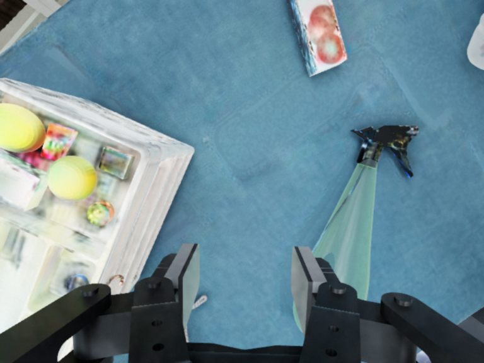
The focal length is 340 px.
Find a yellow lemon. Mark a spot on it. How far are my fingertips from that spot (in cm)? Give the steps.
Where the fingertips would meet: at (245, 269), depth ~ 15.2 cm
Yellow lemon: at (72, 178), depth ~ 24.0 cm
Forward = object depth - fingertip depth = 24.0 - 15.2 = 8.8 cm
Right of the fingertips ~ -12.0 cm
Down from the fingertips ~ -4.1 cm
Straight-line distance = sqrt(forward**2 + right**2 + down**2) = sqrt(8.8**2 + (-12.0)**2 + (-4.1)**2) = 15.4 cm
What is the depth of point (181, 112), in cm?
47.7
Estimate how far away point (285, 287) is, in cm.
51.1
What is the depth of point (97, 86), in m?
0.469
